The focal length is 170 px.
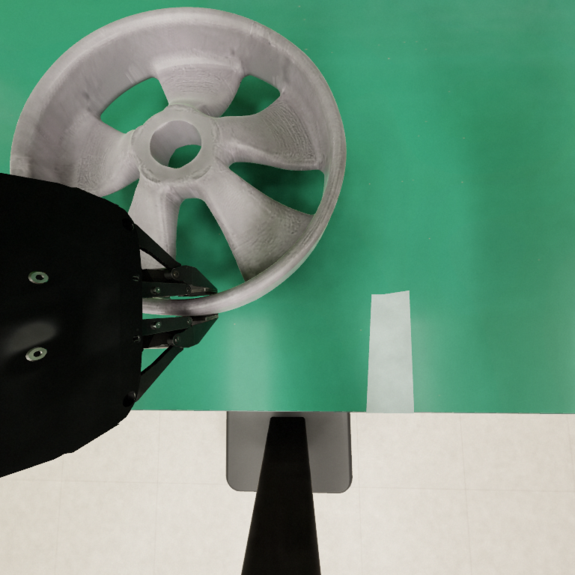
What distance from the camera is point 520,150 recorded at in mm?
223

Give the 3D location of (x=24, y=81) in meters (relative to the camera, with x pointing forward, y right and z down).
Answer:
(0.252, -0.393, -0.308)

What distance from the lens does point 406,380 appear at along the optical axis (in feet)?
0.68

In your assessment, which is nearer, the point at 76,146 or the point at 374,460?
the point at 76,146

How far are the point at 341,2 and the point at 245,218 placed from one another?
376 mm

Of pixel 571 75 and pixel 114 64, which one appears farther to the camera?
pixel 571 75

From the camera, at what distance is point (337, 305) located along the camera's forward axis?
0.22 metres

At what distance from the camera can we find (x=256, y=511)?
42.7cm

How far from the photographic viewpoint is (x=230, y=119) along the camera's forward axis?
0.15 m

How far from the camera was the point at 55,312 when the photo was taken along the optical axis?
0.04 metres

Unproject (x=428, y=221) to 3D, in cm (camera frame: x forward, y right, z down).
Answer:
(22.0, 18.4, -8.5)

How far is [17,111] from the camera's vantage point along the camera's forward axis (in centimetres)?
25.0

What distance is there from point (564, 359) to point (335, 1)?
0.57m

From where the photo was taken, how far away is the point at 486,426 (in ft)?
3.23

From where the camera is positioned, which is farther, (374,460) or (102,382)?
(374,460)

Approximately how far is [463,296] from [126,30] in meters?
0.46

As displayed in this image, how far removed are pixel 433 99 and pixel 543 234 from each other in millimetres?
228

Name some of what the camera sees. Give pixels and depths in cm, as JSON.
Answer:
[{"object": "gray wheel", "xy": [280, 243], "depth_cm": 16.9}]
